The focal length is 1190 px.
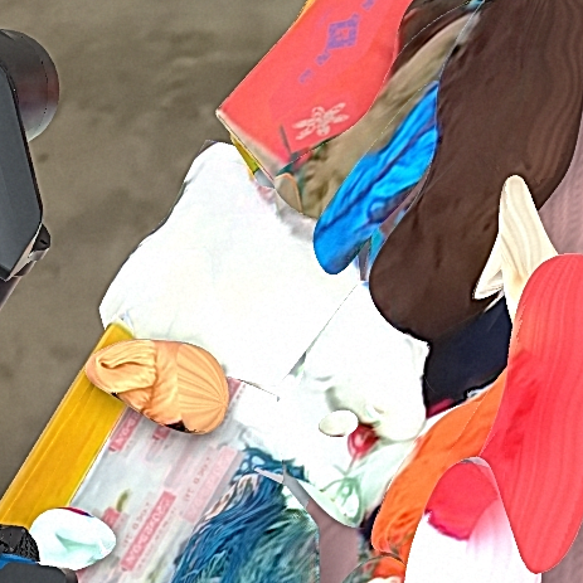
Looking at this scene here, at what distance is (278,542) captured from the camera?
1018 millimetres

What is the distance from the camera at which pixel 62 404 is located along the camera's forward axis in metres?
1.18

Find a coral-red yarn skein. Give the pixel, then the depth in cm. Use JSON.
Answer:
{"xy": [567, 384], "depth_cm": 88.1}

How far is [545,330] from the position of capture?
3.026 ft

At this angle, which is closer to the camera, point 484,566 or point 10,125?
point 10,125

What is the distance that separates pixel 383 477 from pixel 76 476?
293 millimetres

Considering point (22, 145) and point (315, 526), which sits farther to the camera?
point (315, 526)

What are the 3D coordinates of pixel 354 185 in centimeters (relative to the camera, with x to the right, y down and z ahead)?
(6.3, -10.7, 120.3)

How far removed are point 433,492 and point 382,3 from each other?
0.67 m

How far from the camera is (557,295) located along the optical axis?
94.1 centimetres

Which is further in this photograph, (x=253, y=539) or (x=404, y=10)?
(x=404, y=10)

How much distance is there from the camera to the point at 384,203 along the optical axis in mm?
1183

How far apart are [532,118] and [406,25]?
253 mm

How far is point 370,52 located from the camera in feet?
4.36

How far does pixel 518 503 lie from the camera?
841mm

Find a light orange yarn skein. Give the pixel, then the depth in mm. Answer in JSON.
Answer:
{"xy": [178, 372], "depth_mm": 1145}

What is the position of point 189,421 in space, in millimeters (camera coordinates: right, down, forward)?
(-97, 122, 1131)

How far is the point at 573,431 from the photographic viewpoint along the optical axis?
860 mm

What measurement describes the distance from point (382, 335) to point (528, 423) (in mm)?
294
